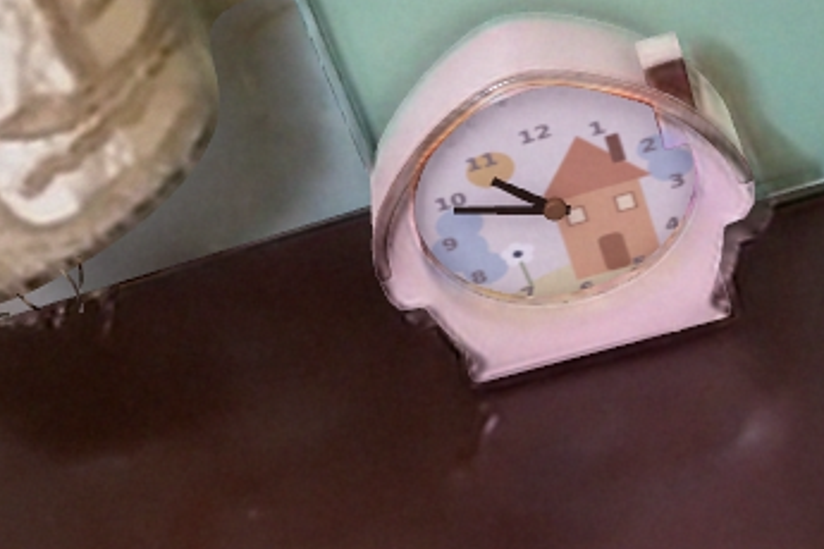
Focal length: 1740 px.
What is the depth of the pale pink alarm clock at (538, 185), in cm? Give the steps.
Actual size ≈ 11.0 cm
Edges: (372, 230), (737, 133)
Size in pixels = √((737 − 372)² + (230 − 133)²) = 378 px
Distance = focal length × actual size / size in pixels = 1740 × 11.0 / 378 = 50.6 cm
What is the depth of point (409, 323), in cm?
60.5
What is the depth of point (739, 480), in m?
0.507
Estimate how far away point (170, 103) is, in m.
0.572
